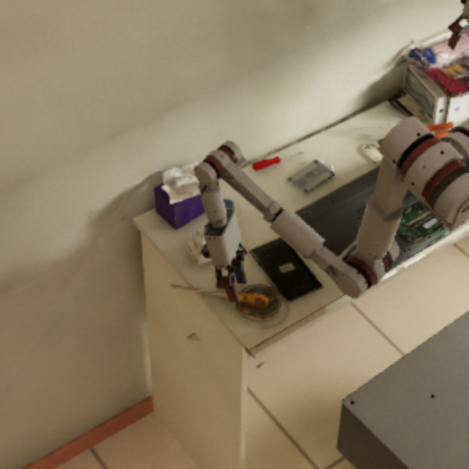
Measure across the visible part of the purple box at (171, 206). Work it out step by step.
True span ≈ 10.4 cm
Edge pixels: (155, 202), (199, 215)
Span in the image = √((199 - 155)² + (215 - 202)²) = 46 px
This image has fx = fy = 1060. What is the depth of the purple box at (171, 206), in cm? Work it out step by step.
Depth = focal length × true span / span in the image = 1060 × 10.4 / 46 = 239.7 cm
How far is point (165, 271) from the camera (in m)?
2.417
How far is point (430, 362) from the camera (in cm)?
264.3
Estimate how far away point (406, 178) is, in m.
1.698
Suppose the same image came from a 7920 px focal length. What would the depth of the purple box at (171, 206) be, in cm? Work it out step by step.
Depth = focal length × true span / span in the image = 7920 × 10.4 / 46 = 1790.6 cm
